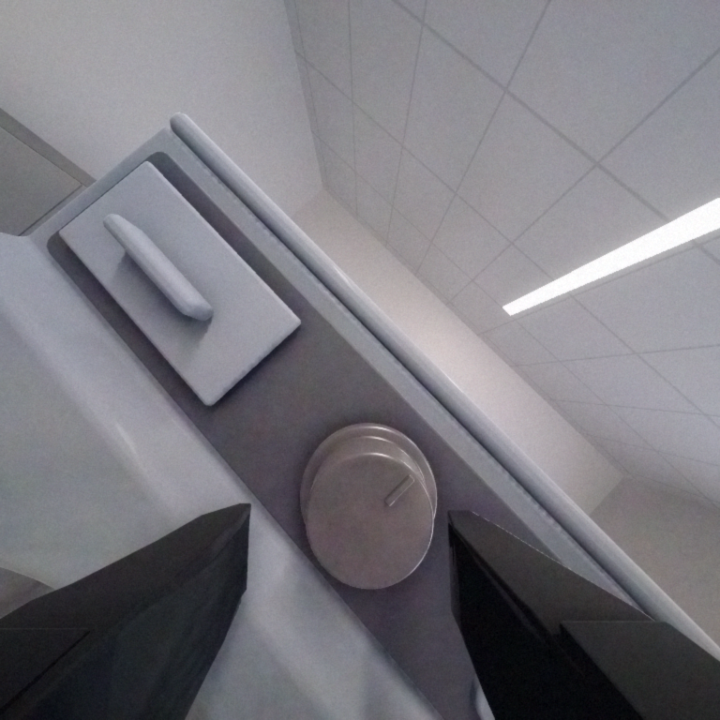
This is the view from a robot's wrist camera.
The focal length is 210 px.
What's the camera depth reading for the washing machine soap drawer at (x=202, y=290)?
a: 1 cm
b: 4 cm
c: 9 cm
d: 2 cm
c

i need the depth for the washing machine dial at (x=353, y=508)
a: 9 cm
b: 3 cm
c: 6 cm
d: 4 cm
c

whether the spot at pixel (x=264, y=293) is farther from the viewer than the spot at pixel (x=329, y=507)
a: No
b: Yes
b

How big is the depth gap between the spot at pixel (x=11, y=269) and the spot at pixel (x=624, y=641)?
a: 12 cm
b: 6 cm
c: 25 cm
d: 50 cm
b

